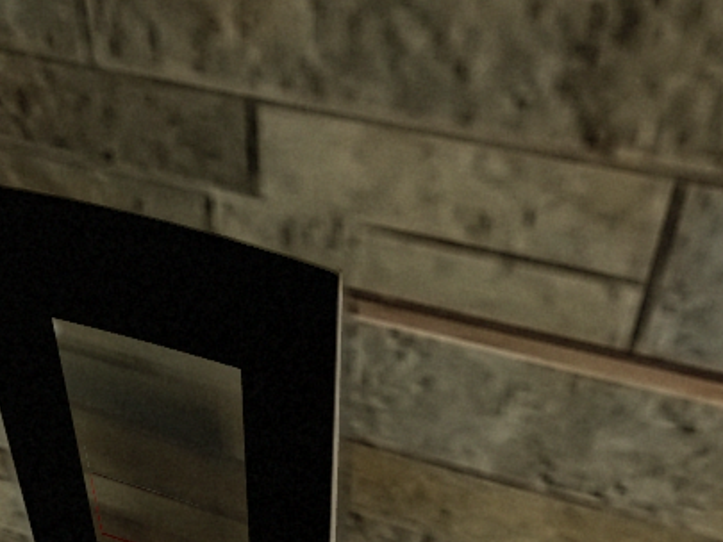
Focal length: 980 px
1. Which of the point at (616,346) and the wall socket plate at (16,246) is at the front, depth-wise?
the point at (616,346)
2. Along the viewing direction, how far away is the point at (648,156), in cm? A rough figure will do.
14 centimetres
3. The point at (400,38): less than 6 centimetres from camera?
no
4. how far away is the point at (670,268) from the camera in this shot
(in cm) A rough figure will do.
15 centimetres
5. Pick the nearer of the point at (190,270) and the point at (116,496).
the point at (190,270)
